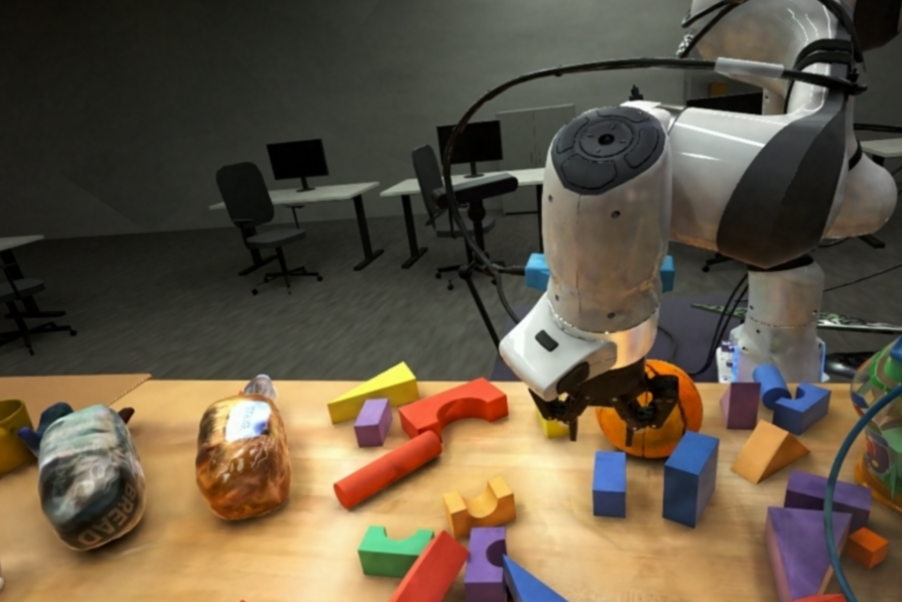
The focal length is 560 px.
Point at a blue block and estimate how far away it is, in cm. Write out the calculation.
Pixel: (606, 472)
Endpoints: (609, 452), (609, 517)
Apparent size = 517 - 452 = 65 px
Real size ≈ 8.1 cm
Distance = focal length · real size / apparent size = 560 · 8.1 / 65 = 69.8 cm
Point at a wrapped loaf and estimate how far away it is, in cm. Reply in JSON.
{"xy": [86, 482], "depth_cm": 66.9}
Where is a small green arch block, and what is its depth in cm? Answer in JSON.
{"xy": [377, 559], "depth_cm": 59.7}
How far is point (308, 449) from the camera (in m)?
0.85
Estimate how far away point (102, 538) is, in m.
0.68
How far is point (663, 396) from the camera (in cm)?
50.9
